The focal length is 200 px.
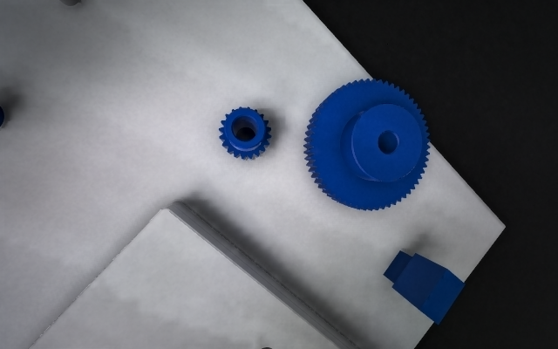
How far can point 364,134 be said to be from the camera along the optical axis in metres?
0.081

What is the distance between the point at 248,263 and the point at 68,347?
7.1 centimetres

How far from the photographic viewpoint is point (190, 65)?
0.089m

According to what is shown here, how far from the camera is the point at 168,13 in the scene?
0.087m

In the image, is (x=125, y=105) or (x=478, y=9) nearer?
(x=125, y=105)

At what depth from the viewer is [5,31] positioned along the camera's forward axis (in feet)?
0.257

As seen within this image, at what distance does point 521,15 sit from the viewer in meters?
0.124

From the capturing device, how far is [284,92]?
96 millimetres

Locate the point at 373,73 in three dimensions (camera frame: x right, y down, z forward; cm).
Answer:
(5.3, -5.7, 11.0)

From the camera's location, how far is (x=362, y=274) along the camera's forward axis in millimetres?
105

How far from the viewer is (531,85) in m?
0.127

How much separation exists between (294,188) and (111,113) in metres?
0.088

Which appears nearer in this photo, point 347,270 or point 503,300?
point 347,270

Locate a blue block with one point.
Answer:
(411, 273)

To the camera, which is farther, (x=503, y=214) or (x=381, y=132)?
(x=503, y=214)

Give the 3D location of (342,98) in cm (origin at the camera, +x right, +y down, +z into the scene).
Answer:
(2.9, -3.5, 9.0)

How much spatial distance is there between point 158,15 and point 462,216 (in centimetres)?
18.9

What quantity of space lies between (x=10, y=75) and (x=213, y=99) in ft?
0.260
